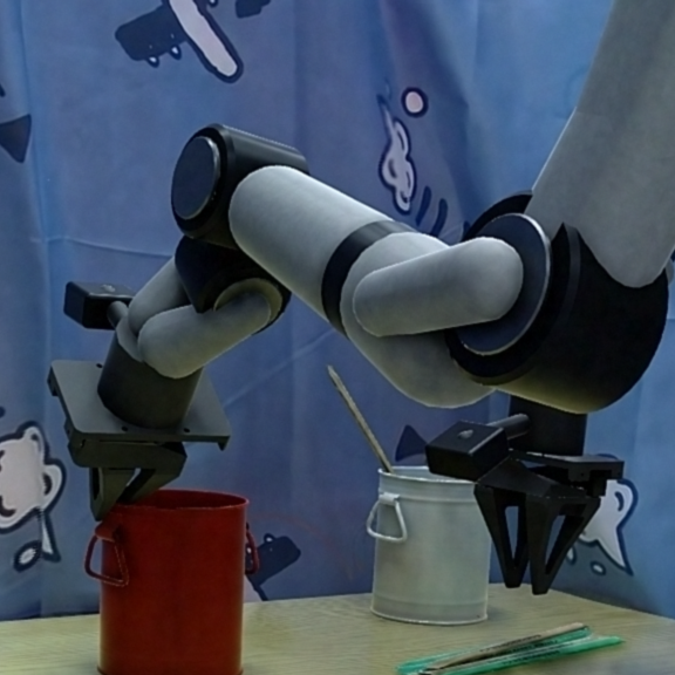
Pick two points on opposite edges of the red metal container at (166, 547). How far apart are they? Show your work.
Real size ~ 9.2 cm
Opposite edges: (101, 588), (243, 588)
Size in the image = 243 - 101 = 142 px
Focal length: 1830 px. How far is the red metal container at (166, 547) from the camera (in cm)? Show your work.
Distance = focal length * real size / size in the image = 1830 * 9.2 / 142 = 118.6 cm
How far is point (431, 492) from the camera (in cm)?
142.9
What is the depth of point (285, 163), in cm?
101.5
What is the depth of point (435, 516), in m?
1.43
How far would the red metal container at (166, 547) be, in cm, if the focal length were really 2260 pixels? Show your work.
Distance = focal length * real size / size in the image = 2260 * 9.2 / 142 = 146.4 cm
